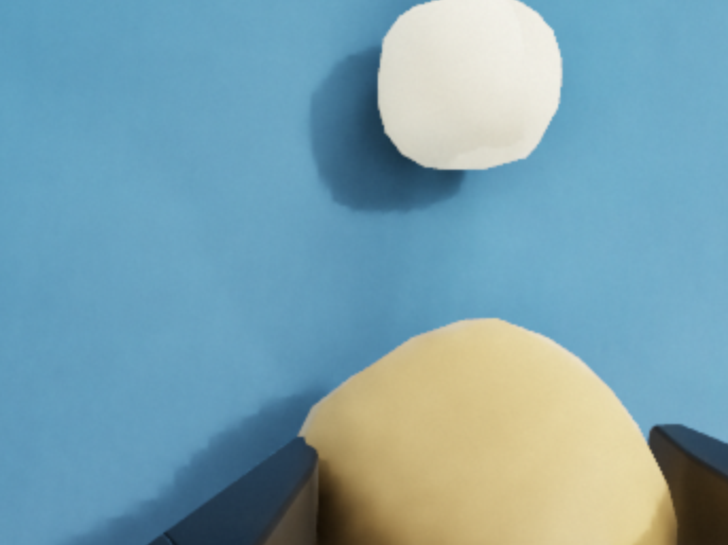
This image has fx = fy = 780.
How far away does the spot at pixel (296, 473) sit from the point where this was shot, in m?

0.091 m

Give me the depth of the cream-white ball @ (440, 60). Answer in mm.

121 mm

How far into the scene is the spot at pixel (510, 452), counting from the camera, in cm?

8.4 cm

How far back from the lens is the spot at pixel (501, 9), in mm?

122 mm

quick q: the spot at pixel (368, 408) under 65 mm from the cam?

no

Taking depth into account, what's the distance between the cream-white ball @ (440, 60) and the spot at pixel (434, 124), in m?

0.010 m

